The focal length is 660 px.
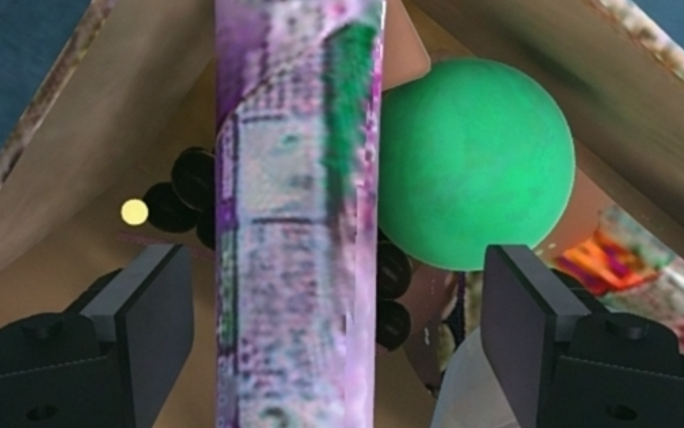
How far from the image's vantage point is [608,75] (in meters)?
0.158

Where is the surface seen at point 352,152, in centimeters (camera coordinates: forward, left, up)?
(15.0, -0.2, 1.4)

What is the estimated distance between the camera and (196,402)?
0.174m

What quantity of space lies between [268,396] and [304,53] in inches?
3.12

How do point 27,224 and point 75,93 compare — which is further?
point 27,224

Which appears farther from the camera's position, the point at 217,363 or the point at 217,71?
the point at 217,71

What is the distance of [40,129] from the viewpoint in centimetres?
12.6

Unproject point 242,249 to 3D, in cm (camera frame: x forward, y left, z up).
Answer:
(14.3, 2.2, -0.8)

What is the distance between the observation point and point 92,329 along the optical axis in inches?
3.27

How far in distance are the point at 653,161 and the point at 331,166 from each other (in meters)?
0.120

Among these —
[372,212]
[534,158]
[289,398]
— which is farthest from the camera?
[534,158]

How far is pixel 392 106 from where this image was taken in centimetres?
18.7

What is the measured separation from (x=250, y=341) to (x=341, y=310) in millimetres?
20

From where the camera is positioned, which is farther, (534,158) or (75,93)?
(534,158)

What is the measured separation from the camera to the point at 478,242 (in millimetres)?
180

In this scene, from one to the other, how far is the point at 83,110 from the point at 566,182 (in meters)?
0.127

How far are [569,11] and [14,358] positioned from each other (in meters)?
0.121

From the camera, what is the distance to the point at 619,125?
0.650ft

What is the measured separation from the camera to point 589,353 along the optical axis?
7.7 centimetres

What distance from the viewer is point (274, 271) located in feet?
0.455

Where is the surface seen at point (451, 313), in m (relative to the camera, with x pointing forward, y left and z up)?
(0.243, -0.041, -0.037)

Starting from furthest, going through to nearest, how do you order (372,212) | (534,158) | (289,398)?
(534,158)
(372,212)
(289,398)
